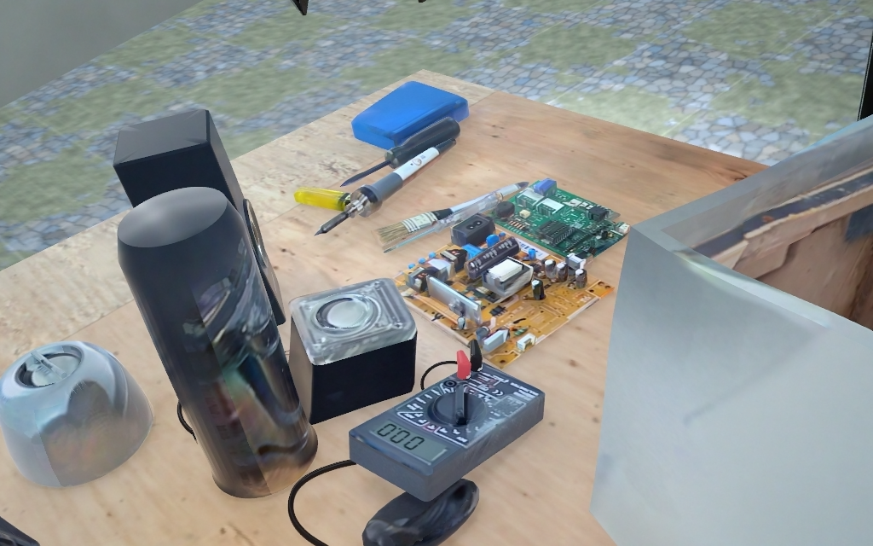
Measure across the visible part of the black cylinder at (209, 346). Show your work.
True size ≈ 6.9 cm
Endpoints: (163, 366), (275, 319)
Size in the image = √((275 − 163)² + (366 − 319)²) = 121 px
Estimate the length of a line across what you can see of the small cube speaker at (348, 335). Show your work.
True size ≈ 8.9 cm
Endpoints: (333, 288), (371, 404)
Size in the image = √((371 − 333)² + (404 − 288)²) = 122 px
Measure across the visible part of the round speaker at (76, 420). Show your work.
True size ≈ 10.4 cm
Endpoints: (39, 346), (104, 476)
Size in the image = √((104 − 39)² + (476 − 346)²) = 145 px
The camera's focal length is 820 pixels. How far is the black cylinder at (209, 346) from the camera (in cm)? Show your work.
Depth = focal length × true size ÷ size in the image = 820 × 6.9 ÷ 121 = 46.8 cm
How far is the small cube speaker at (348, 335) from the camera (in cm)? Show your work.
Depth = focal length × true size ÷ size in the image = 820 × 8.9 ÷ 122 = 59.8 cm
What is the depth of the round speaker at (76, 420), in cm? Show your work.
Depth = focal length × true size ÷ size in the image = 820 × 10.4 ÷ 145 = 58.8 cm
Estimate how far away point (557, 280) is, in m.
0.672
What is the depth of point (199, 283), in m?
0.435
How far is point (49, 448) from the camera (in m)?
0.547
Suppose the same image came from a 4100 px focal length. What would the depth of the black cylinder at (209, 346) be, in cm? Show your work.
Depth = focal length × true size ÷ size in the image = 4100 × 6.9 ÷ 121 = 233.8 cm
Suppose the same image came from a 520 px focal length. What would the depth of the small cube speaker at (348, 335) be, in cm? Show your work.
Depth = focal length × true size ÷ size in the image = 520 × 8.9 ÷ 122 = 37.9 cm
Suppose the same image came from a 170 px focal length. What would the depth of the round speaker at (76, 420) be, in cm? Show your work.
Depth = focal length × true size ÷ size in the image = 170 × 10.4 ÷ 145 = 12.2 cm
